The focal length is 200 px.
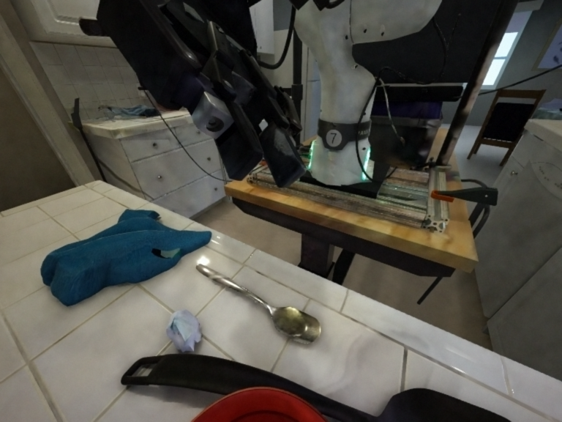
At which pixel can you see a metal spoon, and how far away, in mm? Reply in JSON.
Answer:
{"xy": [299, 328], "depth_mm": 234}

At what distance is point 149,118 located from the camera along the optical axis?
1.52m

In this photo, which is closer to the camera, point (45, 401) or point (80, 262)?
point (45, 401)

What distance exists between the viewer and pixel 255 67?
14.4 cm

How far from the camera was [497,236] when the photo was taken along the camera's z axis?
115.7 centimetres

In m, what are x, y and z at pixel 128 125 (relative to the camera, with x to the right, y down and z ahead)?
(-0.959, -0.536, 1.287)

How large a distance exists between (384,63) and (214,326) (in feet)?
2.69

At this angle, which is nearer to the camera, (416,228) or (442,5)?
(416,228)

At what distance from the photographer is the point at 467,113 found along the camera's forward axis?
0.50 metres

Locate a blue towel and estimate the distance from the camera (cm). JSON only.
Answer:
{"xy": [103, 261], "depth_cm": 27.5}

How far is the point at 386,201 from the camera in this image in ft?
1.48

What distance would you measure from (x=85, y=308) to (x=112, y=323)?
0.167ft

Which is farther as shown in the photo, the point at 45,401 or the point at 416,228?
the point at 416,228

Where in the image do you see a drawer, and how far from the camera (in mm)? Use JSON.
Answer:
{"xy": [151, 141], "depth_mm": 1410}

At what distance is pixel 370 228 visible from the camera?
0.44m

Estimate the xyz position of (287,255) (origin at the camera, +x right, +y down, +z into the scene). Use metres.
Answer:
(0.048, 0.343, 1.584)

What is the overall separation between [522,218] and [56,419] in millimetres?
1604

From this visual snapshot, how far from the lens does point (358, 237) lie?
1.535 ft

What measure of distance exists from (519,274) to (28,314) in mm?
1516

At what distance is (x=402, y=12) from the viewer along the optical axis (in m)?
0.32
